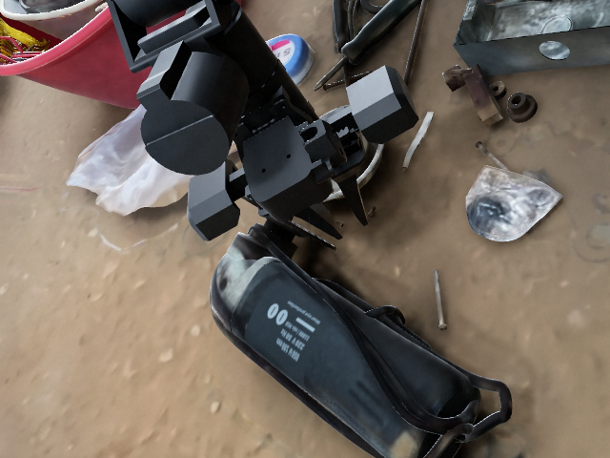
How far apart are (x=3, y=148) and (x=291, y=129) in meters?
0.74

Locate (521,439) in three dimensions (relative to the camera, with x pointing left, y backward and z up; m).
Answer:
(-0.146, -0.634, -0.142)

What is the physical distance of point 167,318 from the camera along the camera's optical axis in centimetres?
90.2

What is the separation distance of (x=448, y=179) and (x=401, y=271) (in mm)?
89

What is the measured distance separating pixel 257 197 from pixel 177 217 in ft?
1.17

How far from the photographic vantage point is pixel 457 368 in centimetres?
64.5

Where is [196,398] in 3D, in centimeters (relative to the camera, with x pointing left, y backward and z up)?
(9.5, -82.6, -14.9)

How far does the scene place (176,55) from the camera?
585 millimetres

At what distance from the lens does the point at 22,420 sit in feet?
3.12

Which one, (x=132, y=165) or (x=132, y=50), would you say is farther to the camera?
(x=132, y=165)

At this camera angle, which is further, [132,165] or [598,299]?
[132,165]

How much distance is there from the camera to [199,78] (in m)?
0.58

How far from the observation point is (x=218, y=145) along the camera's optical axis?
58.0 centimetres

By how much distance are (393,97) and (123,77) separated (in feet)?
1.49

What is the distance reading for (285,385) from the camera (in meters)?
0.71

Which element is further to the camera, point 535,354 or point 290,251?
point 290,251

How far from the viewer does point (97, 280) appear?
39.24 inches
